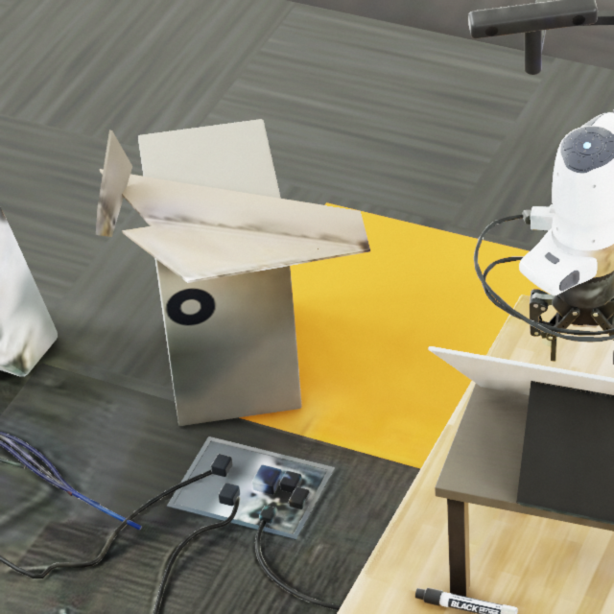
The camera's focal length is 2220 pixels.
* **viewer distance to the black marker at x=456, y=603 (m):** 2.65
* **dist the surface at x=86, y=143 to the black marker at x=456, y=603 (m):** 2.17
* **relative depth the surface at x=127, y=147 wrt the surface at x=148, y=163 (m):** 0.75
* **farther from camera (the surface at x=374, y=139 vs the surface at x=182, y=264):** surface at x=374, y=139
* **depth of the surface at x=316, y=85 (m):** 4.70
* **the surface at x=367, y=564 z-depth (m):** 2.72
